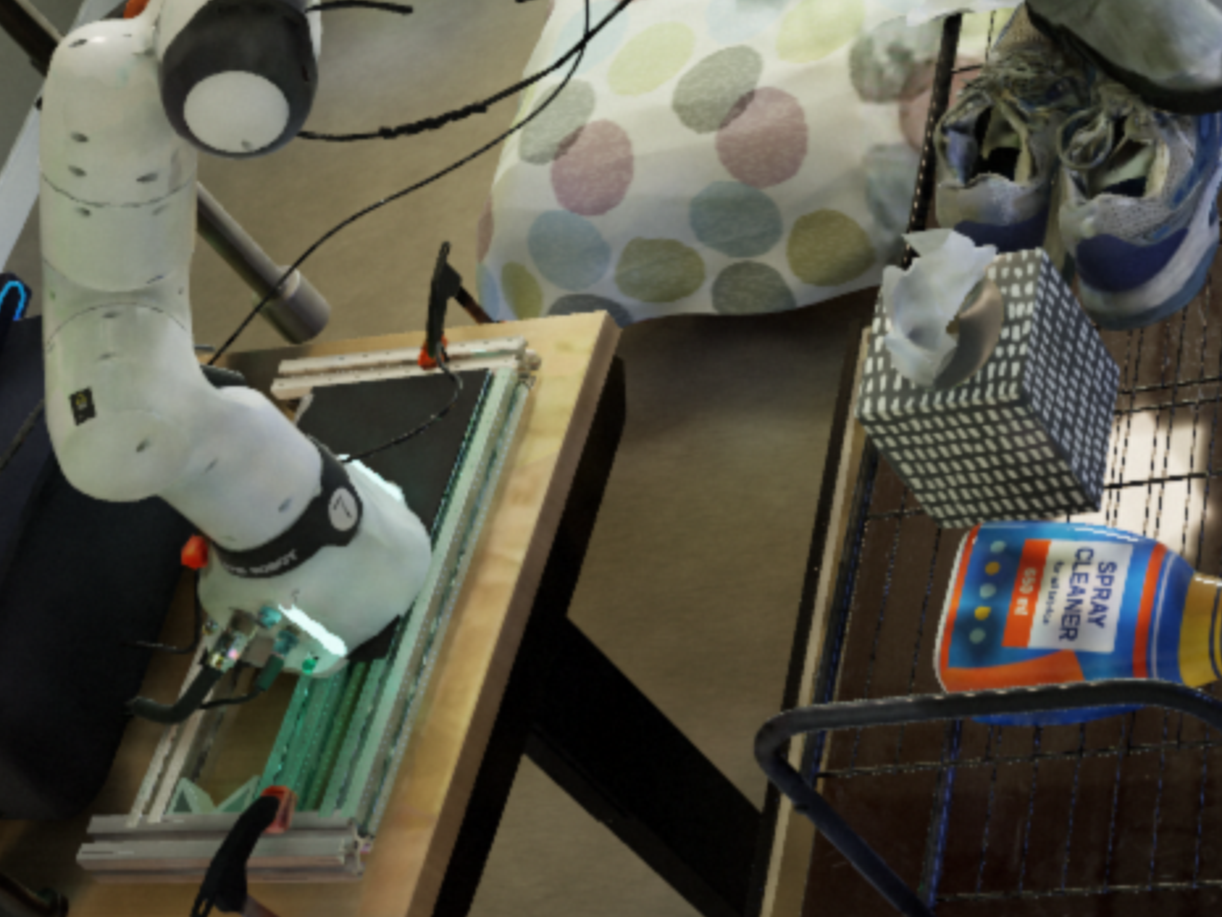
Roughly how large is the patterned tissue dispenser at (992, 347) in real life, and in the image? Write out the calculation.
True span: about 17.8 cm
Edges: (969, 524), (1005, 252)
Span in the image = sqrt((1005 - 969)^2 + (524 - 252)^2) = 274 px
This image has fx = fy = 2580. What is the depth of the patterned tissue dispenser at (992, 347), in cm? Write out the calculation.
Depth = focal length * true span / span in the image = 2580 * 17.8 / 274 = 167.6 cm
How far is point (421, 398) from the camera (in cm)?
231.7
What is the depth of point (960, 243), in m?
1.48
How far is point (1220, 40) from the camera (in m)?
1.64
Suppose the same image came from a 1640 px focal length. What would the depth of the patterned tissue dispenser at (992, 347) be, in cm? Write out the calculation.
Depth = focal length * true span / span in the image = 1640 * 17.8 / 274 = 106.5 cm
